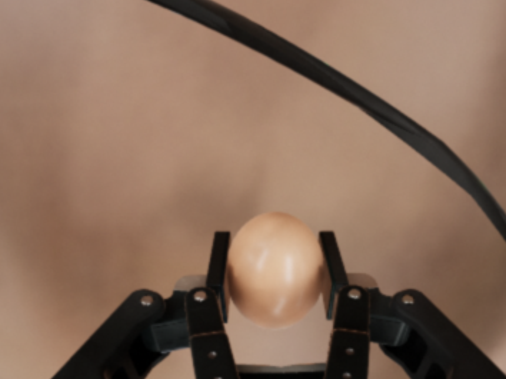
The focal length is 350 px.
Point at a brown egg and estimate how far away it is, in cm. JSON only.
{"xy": [292, 263], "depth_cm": 12.7}
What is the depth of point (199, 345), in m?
0.09
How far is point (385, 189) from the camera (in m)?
0.22
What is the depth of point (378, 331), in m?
0.11
